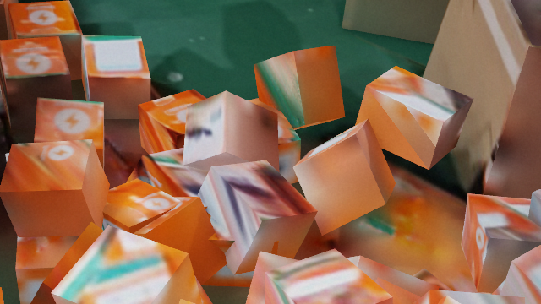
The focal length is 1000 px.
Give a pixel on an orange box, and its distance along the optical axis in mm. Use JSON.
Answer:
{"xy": [44, 17], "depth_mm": 751}

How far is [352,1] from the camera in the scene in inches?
32.74

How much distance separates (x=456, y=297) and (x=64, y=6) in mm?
417

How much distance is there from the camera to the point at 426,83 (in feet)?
2.219

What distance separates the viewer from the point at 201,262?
0.598m

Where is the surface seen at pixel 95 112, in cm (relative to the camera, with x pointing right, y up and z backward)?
(-11.9, 2.7, -68.1)

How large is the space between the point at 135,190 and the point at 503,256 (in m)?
0.227

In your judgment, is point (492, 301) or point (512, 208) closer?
point (492, 301)

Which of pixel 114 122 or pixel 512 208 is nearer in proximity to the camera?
pixel 512 208

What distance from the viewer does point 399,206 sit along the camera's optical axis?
2.312ft

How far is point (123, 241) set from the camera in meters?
0.522

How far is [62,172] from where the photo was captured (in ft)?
1.902

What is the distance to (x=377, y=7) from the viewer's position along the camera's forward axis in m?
0.831

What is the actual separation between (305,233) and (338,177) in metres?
0.044

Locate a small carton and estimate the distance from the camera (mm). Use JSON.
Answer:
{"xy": [31, 202], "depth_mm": 574}

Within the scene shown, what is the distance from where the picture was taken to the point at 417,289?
532 mm

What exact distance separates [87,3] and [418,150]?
0.336 m

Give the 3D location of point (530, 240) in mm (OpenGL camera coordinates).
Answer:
(153, -52, -590)

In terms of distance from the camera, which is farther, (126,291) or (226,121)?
(226,121)
